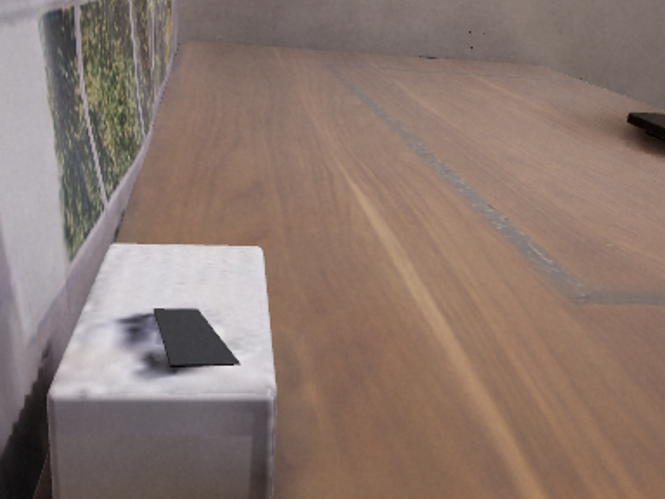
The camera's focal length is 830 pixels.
Query: How far into the scene is point (x=560, y=231), counting from the camera? Answer in millimetres. Tell me briefly.
Result: Approximately 619 mm.
Query: Given 200 mm, is point (x=32, y=297) nearer the camera than that? Write 1 for yes and 0 for no.
Result: 0
Query: Checking: how far is point (x=470, y=136) from my camera right now? Answer in millimetres. Tell me briefly.
Result: Roughly 942 mm.
Query: Would you say point (x=364, y=432) lies more than 500 mm from where the camera is? Write 1 for yes and 0 for no.
Result: 0
Query: Estimate depth: point (x=466, y=21). Answer in millimetres. Tell me briefly.
Result: About 1696 mm from the camera.
